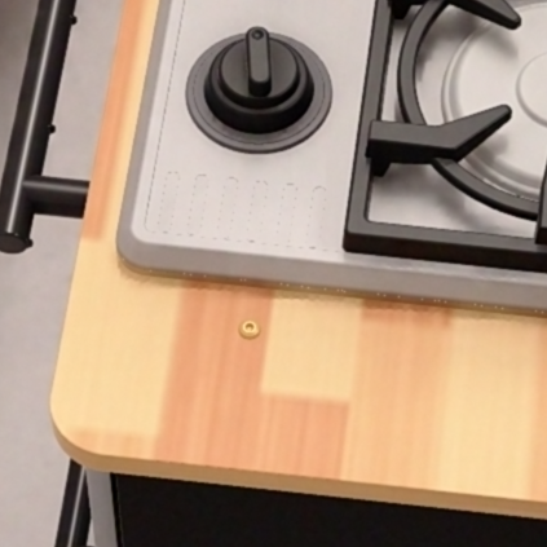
depth at the oven door near [44, 67]:
1101mm.
depth at the point at [289, 16]:
1030mm.
estimated 3D distance, the point at [298, 247] to the point at [289, 16]:
93mm.
which farther the point at [318, 545] vs the point at [7, 96]:
The point at [7, 96].
far object the point at [32, 336] vs the point at [298, 247]:
The point at [32, 336].
